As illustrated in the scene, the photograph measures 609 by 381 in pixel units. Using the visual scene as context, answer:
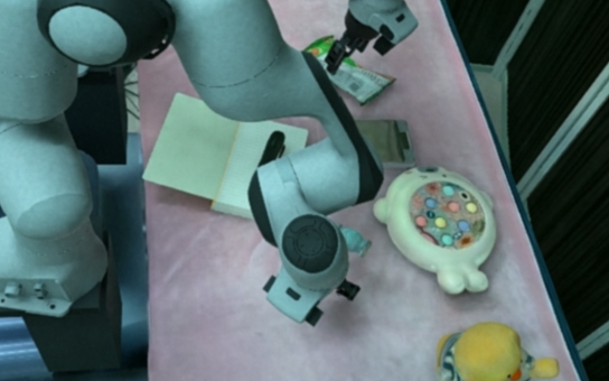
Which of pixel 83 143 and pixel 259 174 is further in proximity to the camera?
pixel 83 143

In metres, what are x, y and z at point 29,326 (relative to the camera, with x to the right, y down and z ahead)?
(-0.474, 0.235, 1.223)

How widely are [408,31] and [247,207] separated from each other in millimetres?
426

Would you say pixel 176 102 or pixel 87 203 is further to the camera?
pixel 176 102

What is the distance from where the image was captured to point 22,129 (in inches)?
33.67

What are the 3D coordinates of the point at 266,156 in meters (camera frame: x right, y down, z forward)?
(-0.068, -0.062, 1.291)

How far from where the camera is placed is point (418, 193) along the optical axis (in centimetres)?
132.4

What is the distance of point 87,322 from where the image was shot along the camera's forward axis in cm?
123.3

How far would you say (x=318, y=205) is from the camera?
3.024 ft

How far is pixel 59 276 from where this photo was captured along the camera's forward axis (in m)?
1.079

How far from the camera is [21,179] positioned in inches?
32.54

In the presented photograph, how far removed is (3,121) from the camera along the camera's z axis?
0.856 m

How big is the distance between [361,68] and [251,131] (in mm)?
295

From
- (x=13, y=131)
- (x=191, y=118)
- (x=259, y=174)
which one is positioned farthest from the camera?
(x=191, y=118)

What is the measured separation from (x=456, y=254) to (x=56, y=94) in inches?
30.15

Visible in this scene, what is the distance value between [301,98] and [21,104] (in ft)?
0.992

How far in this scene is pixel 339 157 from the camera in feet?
2.983

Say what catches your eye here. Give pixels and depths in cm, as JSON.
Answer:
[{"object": "white whack toy", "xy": [432, 229], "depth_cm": 128.7}, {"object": "yellow plush toy", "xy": [464, 364], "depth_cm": 109.4}]
